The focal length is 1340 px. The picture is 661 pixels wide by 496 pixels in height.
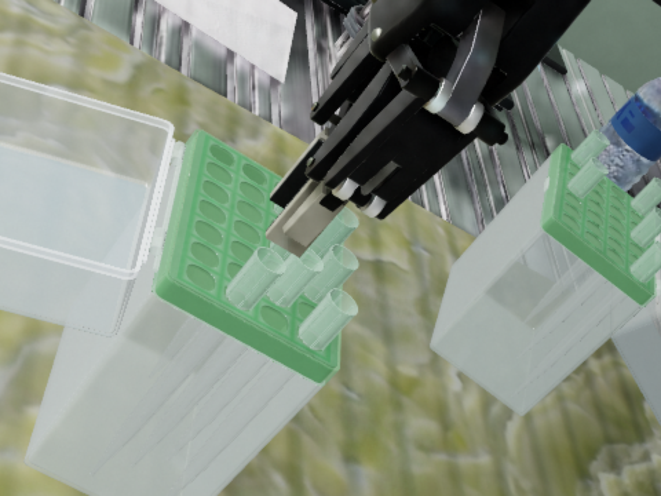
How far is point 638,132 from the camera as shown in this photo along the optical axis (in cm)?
116.5

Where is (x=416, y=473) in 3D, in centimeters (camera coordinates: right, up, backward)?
(5.1, -13.3, -79.0)

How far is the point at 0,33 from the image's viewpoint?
0.853m

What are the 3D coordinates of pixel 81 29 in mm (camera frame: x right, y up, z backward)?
(-170, 149, -918)

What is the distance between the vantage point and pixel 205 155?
2.067ft

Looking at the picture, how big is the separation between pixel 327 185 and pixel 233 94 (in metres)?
0.539

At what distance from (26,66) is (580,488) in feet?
1.487

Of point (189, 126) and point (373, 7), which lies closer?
point (373, 7)

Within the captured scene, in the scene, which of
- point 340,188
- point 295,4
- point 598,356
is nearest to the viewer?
point 340,188

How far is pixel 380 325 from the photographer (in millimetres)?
883

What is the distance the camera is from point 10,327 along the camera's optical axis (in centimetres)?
66.9

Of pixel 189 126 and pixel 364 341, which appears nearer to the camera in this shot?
pixel 364 341

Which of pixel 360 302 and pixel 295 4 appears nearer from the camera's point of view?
pixel 360 302

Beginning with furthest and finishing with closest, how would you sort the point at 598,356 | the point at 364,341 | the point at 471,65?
the point at 598,356, the point at 364,341, the point at 471,65

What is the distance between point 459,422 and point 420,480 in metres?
0.080

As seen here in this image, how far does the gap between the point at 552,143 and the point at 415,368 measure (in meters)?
0.515

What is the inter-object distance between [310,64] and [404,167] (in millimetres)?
680

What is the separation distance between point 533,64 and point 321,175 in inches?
3.54

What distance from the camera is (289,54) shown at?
3.596 ft

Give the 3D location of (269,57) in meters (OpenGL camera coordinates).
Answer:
(-0.049, 0.151, -1.063)

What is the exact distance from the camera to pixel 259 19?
1102mm

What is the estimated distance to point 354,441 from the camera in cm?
77.5

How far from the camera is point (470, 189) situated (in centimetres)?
114.8
